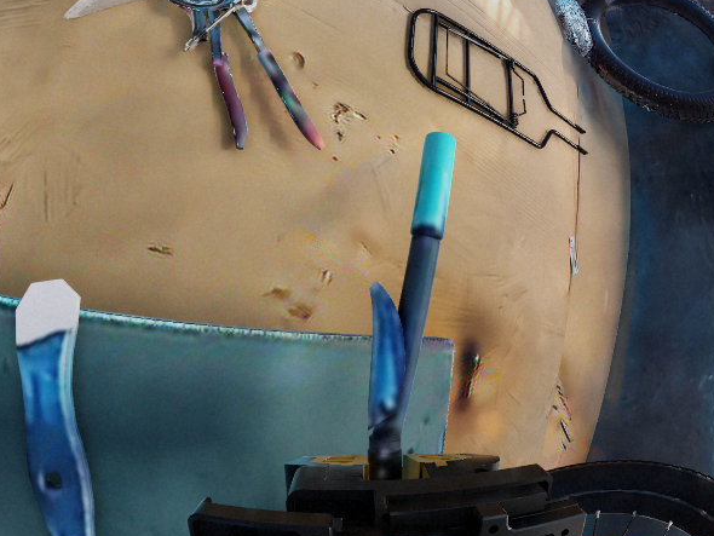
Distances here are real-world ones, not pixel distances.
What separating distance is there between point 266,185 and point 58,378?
0.738ft

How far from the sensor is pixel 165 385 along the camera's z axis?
17.2 cm

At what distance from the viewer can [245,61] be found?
0.311m

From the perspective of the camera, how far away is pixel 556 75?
1.805 ft

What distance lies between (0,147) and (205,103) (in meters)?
0.192

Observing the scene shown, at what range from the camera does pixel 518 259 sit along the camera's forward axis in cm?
45.0

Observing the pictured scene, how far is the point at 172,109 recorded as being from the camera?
28.0 centimetres

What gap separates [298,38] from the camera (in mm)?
337

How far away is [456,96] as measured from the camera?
1.399ft

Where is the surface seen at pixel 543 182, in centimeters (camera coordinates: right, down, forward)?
(26.9, -12.2, 49.1)

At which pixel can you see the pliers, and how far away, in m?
(280, 85), 0.298 m

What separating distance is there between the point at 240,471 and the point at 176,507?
0.045 m

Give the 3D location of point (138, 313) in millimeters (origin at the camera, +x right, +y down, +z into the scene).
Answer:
(-170, 37, 261)

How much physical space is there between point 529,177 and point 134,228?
473 millimetres

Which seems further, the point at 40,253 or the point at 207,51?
the point at 207,51

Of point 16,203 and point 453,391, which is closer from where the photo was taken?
point 16,203

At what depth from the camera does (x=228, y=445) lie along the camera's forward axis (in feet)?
0.602

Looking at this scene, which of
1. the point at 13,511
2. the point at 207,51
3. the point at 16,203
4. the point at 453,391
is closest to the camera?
the point at 13,511
